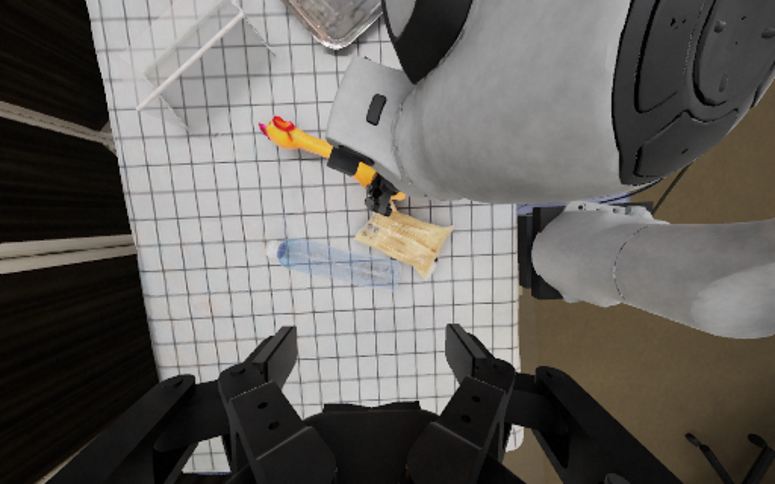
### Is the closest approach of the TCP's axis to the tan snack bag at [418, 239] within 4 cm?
no

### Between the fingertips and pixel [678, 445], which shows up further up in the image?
the fingertips

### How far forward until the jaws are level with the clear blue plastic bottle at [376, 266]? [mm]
252

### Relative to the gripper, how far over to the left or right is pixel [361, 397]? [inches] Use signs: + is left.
1.0

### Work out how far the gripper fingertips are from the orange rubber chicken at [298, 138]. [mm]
340

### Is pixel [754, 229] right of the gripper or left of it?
right

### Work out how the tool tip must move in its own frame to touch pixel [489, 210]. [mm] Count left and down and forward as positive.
(-216, -85, 296)

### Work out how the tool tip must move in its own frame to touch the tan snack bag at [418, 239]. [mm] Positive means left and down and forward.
(-78, -34, 269)

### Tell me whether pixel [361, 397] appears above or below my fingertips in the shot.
below

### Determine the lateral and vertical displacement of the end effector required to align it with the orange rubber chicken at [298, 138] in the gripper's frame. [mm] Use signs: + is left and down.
(114, -195)

